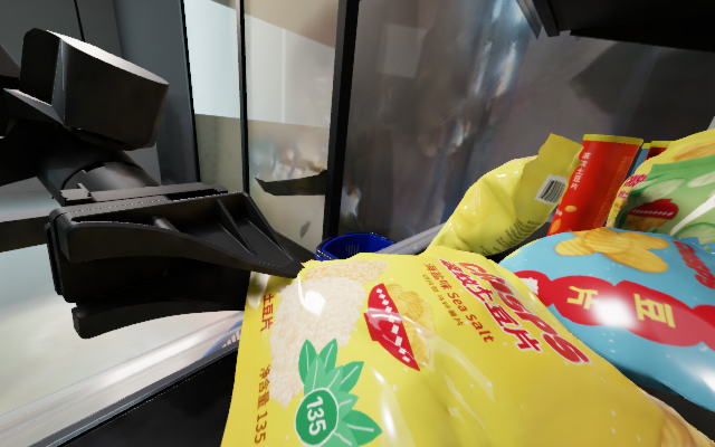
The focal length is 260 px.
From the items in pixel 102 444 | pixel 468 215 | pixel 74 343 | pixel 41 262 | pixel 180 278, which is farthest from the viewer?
pixel 41 262

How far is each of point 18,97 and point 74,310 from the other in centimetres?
14.3

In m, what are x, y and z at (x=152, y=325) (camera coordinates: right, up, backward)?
(-0.794, -0.396, -1.017)

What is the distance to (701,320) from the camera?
0.157m

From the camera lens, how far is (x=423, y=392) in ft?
0.331

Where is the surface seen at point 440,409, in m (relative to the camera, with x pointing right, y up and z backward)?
(0.031, -0.070, -0.098)

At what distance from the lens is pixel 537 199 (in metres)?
0.283

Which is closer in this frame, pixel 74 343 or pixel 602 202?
pixel 602 202

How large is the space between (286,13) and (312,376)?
54.23 inches

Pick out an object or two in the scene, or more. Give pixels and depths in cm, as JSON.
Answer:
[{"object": "yellow chip bag", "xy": [501, 219], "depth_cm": 30.5}]

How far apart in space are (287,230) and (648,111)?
4.328 feet

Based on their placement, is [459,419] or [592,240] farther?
[592,240]

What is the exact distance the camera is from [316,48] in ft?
3.317

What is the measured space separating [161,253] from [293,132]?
45.49 inches

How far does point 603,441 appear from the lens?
9.8 centimetres

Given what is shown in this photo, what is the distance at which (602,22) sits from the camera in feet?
1.669

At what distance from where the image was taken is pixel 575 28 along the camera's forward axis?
544 mm

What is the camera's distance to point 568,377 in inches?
4.29
